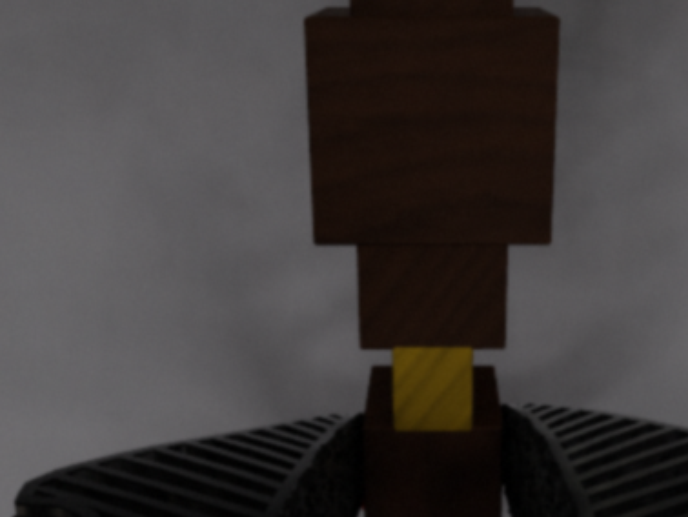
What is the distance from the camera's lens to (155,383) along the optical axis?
0.186 m

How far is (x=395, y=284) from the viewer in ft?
0.379

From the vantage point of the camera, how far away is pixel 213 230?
0.177m

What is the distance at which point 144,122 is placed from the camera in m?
0.171

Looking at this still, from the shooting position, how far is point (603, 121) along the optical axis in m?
0.170

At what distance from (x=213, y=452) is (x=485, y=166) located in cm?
4.4

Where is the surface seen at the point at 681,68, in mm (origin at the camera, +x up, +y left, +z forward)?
(34, -60, 167)

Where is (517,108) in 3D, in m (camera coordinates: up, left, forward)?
(0.017, -0.020, 0.107)

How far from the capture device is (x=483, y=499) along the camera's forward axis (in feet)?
0.404

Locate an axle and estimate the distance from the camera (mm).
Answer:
(475, 115), 108 mm

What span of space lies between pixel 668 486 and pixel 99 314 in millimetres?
119

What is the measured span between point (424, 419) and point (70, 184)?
0.086 m

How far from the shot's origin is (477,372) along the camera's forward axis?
136mm

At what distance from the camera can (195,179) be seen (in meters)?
0.174

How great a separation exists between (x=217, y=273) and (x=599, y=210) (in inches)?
2.81
